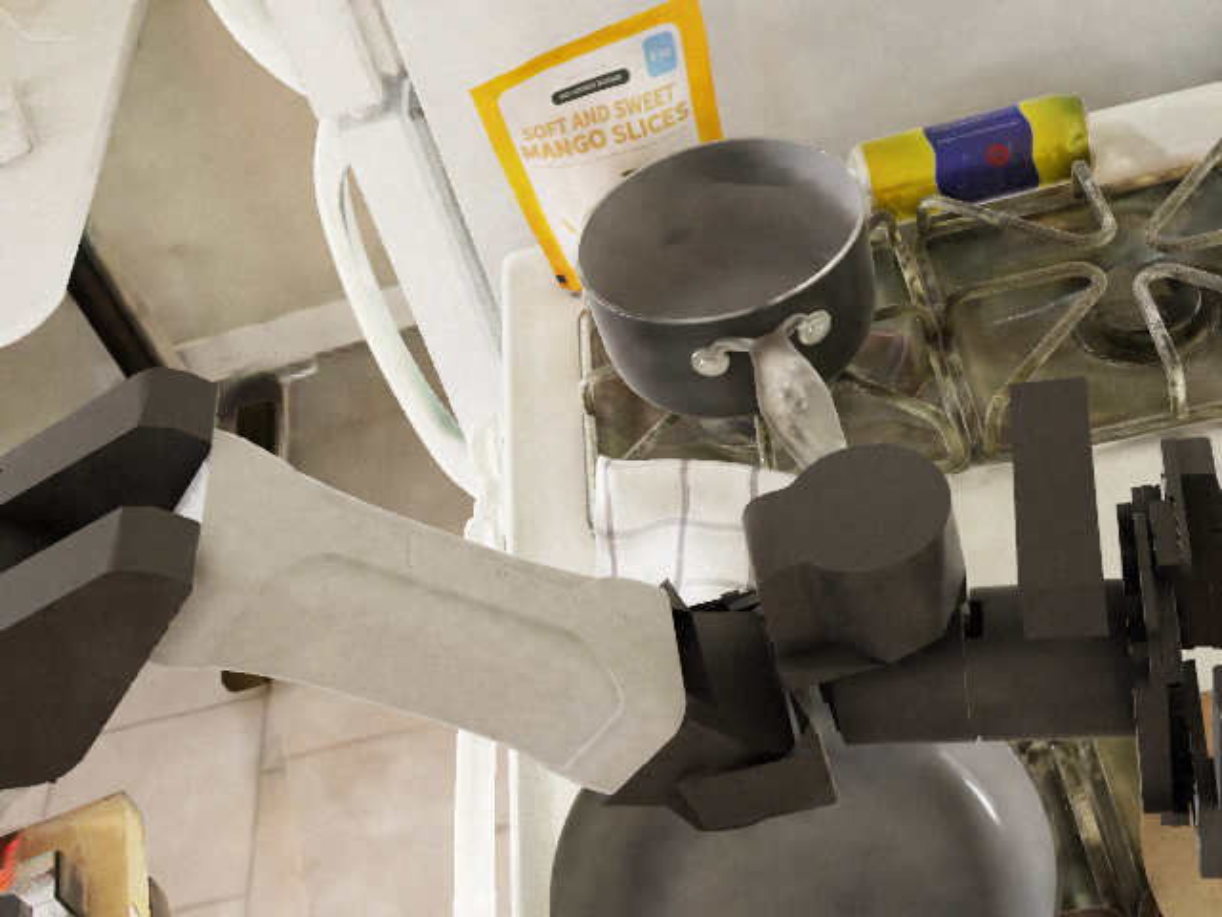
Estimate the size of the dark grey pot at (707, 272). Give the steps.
Physical size ≈ 17.3 cm
Opposite edges: (573, 254), (872, 320)
Size in pixels = √((872 - 573)² + (320 - 254)²) = 306 px
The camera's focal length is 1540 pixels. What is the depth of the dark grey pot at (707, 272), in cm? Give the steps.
Depth = focal length × physical size / size in pixels = 1540 × 17.3 / 306 = 87.1 cm
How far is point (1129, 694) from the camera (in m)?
0.526
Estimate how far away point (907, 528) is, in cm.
50.0
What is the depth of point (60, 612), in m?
0.445
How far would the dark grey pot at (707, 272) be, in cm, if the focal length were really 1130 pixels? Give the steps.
Depth = focal length × physical size / size in pixels = 1130 × 17.3 / 306 = 63.9 cm
